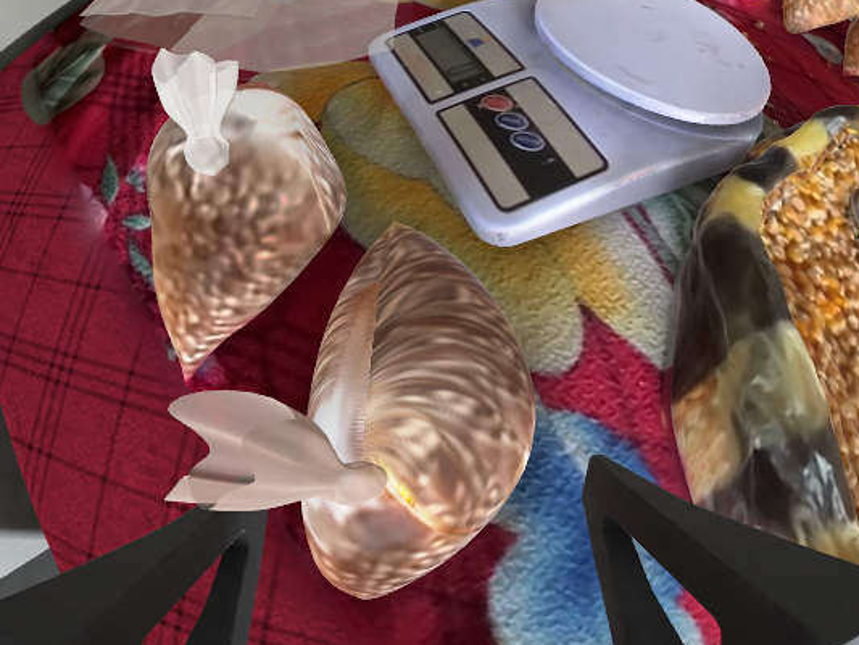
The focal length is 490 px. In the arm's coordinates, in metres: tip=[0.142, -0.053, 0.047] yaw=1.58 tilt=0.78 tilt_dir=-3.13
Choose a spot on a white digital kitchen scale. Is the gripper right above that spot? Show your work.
White digital kitchen scale: at (508, 147)
Spot straight below the gripper: (422, 491)
Gap right in the image: about 0.043 m
Gap up in the image: about 0.141 m
Image right, in the arm's axes = (cos(yaw), sin(yaw)) = (cos(1.58), sin(1.58)) = (-0.009, 1.000)
Image up, in the arm's axes = (-sin(yaw), cos(yaw)) = (-1.000, -0.009)
Move = gap right * image right + gap up * image up = 0.043 * (-0.009, 1.000) + 0.141 * (-1.000, -0.009) = (-0.141, 0.042) m
Goal = tip + move = (0.142, -0.053) + (-0.141, 0.042) = (0.001, -0.011) m
Distance to move = sqrt((-0.141)^2 + 0.042^2) = 0.147 m
Lined up (within 0.02 m)? 0.147 >= 0.02, so no
